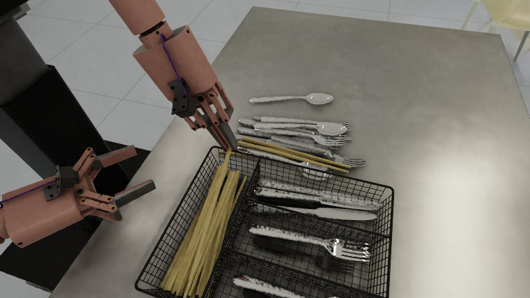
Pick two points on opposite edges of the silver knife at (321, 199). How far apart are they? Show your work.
Real size ≈ 21.5 cm
Edge pixels: (254, 190), (380, 208)
Apparent size = √((380 - 254)² + (208 - 190)²) = 127 px
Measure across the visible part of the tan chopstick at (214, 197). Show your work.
Real size ≈ 21.3 cm
Edge pixels: (190, 281), (229, 148)
Apparent size = √((229 - 190)² + (281 - 148)²) = 139 px
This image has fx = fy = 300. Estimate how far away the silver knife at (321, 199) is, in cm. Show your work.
Distance from the camera = focal length × real size / apparent size = 300 × 21.5 / 127 = 50.8 cm
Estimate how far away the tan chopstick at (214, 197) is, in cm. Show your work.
Distance from the camera = focal length × real size / apparent size = 300 × 21.3 / 139 = 46.0 cm
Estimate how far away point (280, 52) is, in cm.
83.4
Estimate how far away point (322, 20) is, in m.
0.94
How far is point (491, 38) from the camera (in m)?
0.85
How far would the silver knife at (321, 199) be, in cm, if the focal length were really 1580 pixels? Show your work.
Distance from the camera = focal length × real size / apparent size = 1580 × 21.5 / 127 = 267.5 cm
